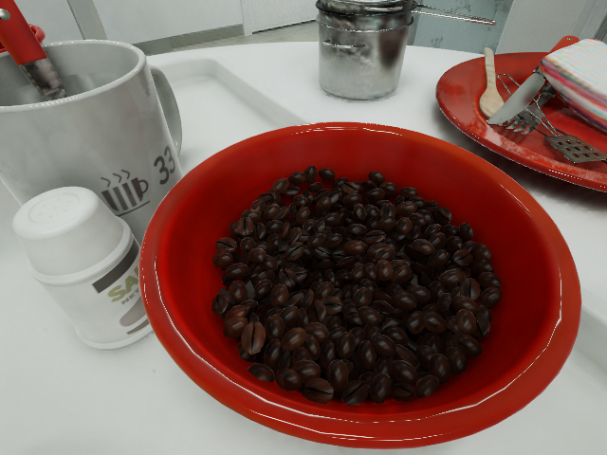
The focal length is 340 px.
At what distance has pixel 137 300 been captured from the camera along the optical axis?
0.497 ft

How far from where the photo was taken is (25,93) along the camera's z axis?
0.177 metres

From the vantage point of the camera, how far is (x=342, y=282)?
173mm

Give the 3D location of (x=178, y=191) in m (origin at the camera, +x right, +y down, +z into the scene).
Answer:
(-0.055, -0.016, 0.151)

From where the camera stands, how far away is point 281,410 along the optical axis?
3.38 inches

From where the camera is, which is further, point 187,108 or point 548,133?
point 187,108

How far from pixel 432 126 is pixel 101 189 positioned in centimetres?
27.3

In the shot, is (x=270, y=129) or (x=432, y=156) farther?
(x=270, y=129)

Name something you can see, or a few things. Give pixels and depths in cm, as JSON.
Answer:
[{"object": "white salt shaker", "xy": [60, 245], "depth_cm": 12.0}, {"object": "saucepan", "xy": [382, 20], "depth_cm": 29.7}]

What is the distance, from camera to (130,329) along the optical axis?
0.155m

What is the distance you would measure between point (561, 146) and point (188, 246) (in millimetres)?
288

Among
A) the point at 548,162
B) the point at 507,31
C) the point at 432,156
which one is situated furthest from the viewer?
the point at 507,31

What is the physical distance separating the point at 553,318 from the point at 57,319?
0.697 feet

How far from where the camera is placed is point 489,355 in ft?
0.383

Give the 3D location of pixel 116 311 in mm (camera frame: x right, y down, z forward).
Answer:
(-80, 36, 145)

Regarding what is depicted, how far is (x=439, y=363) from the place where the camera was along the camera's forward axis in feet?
0.395

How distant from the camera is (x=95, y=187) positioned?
15.2cm

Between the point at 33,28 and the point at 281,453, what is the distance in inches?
12.91
